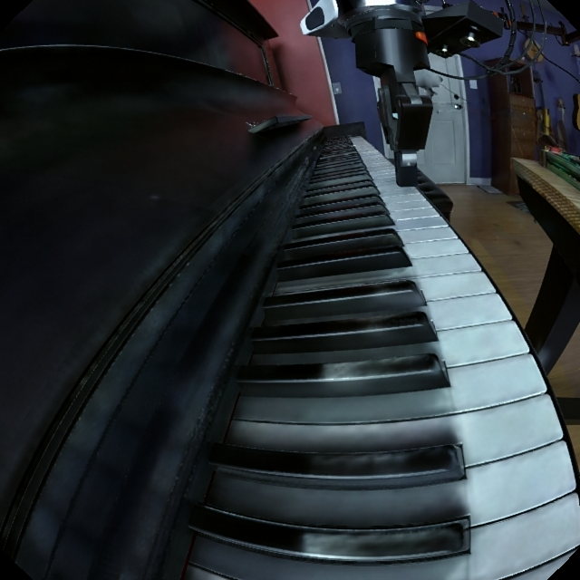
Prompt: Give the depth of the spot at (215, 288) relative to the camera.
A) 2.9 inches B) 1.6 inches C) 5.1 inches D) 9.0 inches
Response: C) 5.1 inches

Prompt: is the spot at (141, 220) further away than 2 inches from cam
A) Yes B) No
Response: A) Yes

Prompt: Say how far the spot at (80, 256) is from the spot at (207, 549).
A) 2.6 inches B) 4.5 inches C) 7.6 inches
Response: B) 4.5 inches

